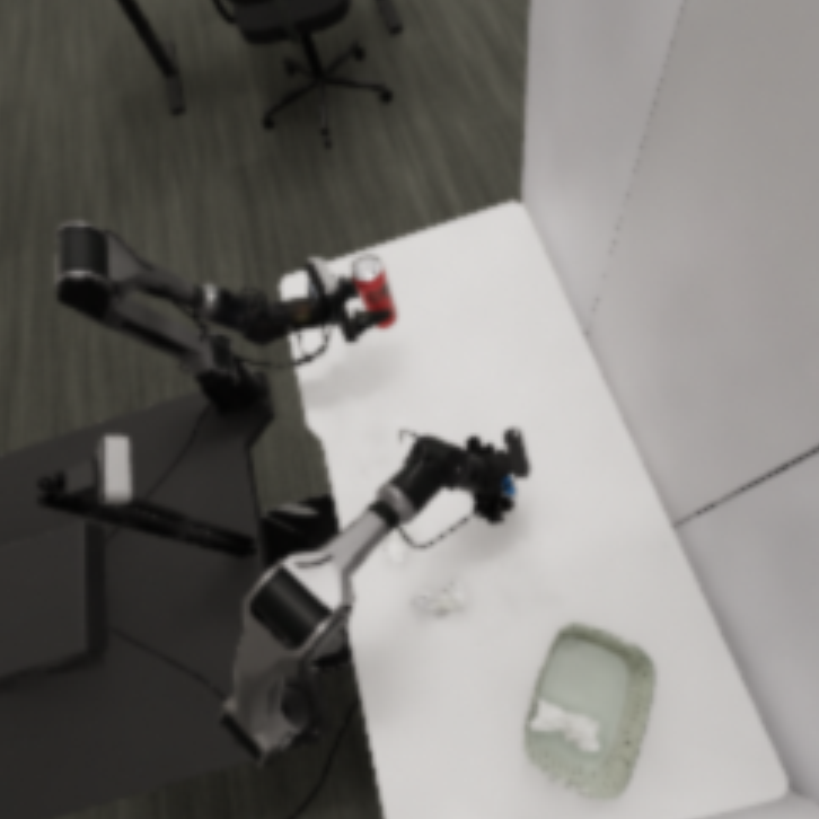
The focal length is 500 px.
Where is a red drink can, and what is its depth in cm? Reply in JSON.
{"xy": [370, 275], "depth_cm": 83.2}
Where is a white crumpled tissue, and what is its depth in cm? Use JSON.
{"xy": [549, 722], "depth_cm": 77.8}
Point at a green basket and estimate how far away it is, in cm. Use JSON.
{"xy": [610, 695], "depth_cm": 79.2}
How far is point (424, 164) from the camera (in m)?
2.248
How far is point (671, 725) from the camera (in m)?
0.770
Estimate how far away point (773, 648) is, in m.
0.667
